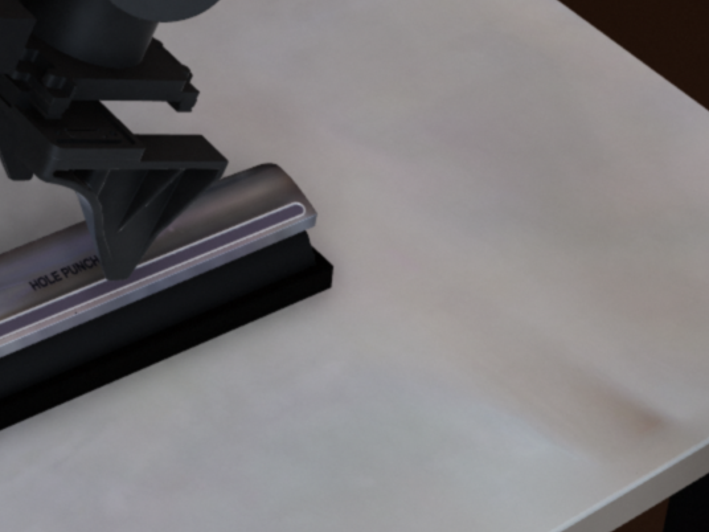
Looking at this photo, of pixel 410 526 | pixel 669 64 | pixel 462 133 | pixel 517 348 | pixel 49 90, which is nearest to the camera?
pixel 49 90

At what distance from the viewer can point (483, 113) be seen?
1.50 meters

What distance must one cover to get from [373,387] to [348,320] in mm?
45

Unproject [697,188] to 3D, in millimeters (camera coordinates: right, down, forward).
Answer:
(169, -38, 1466)

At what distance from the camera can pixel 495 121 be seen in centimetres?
149.5

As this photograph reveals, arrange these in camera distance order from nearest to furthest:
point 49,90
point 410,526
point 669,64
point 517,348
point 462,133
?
point 49,90 → point 410,526 → point 517,348 → point 462,133 → point 669,64

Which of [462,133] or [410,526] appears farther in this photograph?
[462,133]

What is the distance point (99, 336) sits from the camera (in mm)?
1315

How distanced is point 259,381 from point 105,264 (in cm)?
10.4

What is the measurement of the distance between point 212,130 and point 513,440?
252 millimetres

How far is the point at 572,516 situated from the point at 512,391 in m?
0.08

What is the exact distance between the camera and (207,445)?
1.30 metres

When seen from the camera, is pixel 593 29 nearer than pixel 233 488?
No

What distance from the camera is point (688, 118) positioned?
4.952 feet

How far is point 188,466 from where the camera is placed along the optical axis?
1.29 metres

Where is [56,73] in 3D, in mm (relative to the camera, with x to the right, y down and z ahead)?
(-119, -77, 1189)

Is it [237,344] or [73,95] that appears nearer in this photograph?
[73,95]

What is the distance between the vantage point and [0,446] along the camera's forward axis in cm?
129.0

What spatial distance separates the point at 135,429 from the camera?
1.30 m

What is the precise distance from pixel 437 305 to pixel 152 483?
17.9 cm

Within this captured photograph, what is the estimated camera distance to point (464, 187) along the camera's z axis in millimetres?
1452

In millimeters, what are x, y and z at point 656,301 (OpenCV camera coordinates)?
(142, 16, 1399)

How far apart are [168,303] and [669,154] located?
0.29 metres
